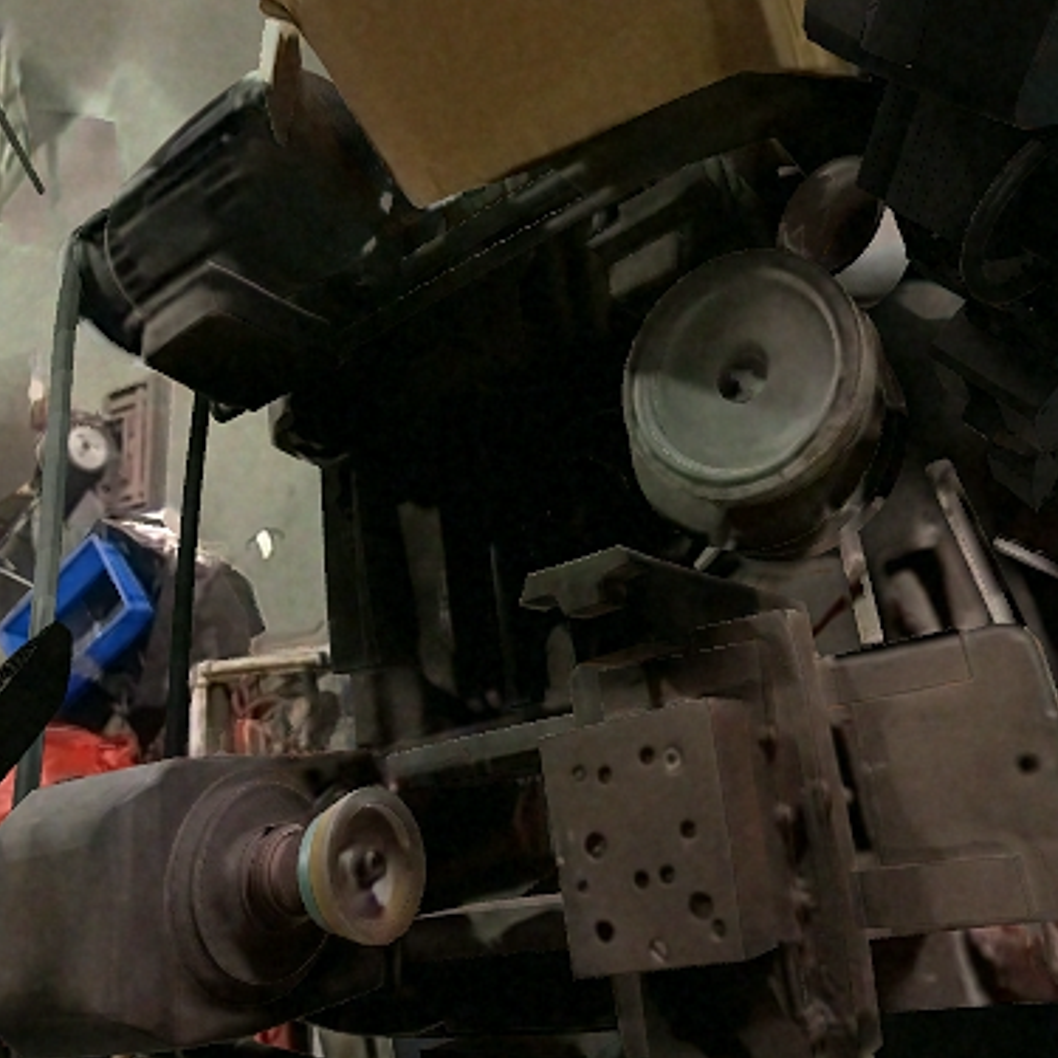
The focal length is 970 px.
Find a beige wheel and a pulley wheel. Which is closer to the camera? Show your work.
Beige wheel: at (337, 861), depth ~ 48.5 cm
Pulley wheel: at (678, 407), depth ~ 64.4 cm
Depths: 48.5 < 64.4
Answer: beige wheel
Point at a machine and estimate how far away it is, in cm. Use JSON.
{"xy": [681, 774], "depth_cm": 44.0}
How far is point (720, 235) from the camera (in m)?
0.672
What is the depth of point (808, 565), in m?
0.681
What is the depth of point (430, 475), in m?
0.907
